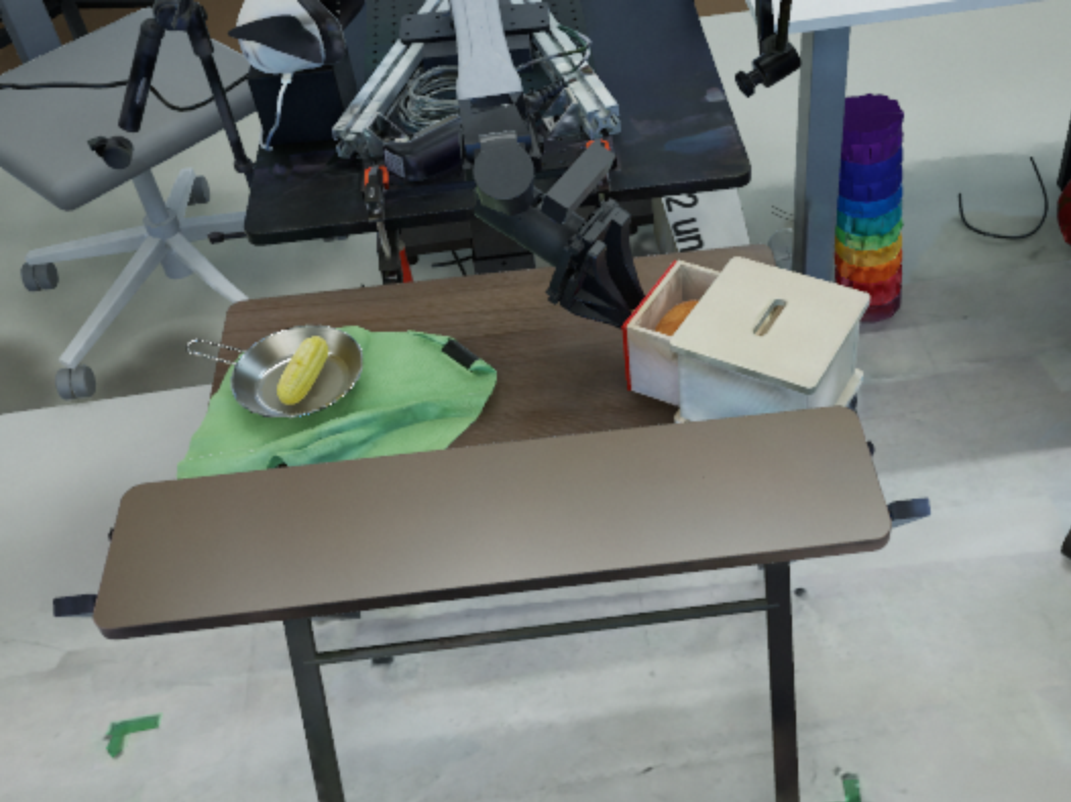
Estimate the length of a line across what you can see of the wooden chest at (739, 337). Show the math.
Actual size: about 23.1 cm
Opposite edges: (623, 345), (858, 329)
Size in the image = sqrt((858 - 623)^2 + (345 - 329)^2) = 236 px
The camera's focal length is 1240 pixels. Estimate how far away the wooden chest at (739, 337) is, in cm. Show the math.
Depth = focal length * actual size / size in the image = 1240 * 23.1 / 236 = 121.4 cm
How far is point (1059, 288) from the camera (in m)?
2.41
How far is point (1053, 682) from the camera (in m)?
1.81
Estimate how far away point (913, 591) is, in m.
1.94
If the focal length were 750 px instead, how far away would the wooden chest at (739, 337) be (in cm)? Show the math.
Depth = focal length * actual size / size in the image = 750 * 23.1 / 236 = 73.4 cm
